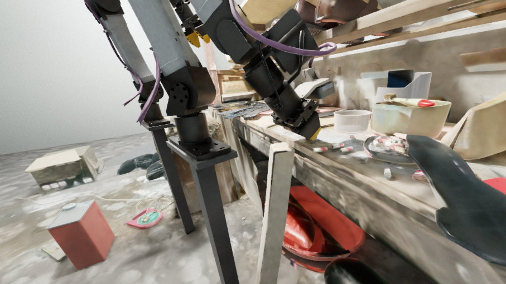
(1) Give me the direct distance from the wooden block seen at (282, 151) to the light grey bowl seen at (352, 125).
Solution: 7.4in
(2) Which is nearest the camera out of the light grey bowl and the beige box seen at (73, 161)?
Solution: the light grey bowl
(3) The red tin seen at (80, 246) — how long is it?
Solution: 11.1in
